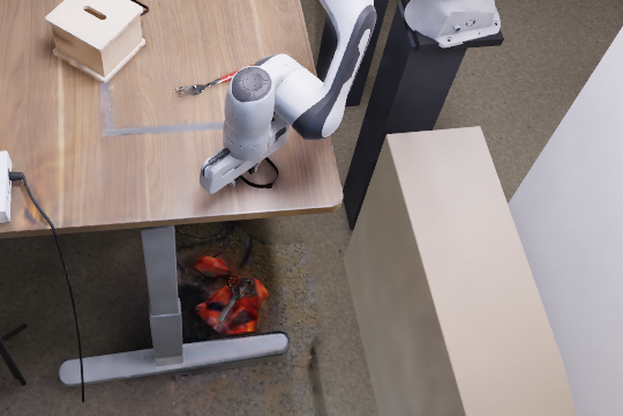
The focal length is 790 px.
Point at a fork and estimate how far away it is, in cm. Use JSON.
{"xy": [229, 76], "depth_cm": 174.0}
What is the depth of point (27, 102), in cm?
168.3
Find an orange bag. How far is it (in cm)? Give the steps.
Pixel: (215, 305)
Endpoints: (213, 328), (267, 290)
Span in pixels = √((267 − 213)² + (328 − 290)²) = 66 px
True span ≈ 20.3 cm
Distance from the camera = focal length × true span / span in pixels = 790 × 20.3 / 66 = 243.0 cm
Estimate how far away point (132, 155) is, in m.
1.63
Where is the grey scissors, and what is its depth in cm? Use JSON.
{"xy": [233, 299], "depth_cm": 237.0}
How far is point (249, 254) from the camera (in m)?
2.51
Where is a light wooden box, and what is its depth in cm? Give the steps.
Pixel: (109, 41)
Endpoints: (55, 41), (145, 41)
Span in pixels = 145 − 55 = 90 px
True span ≈ 19.5 cm
Distance from the camera = focal length × true span / span in pixels = 790 × 19.5 / 90 = 171.2 cm
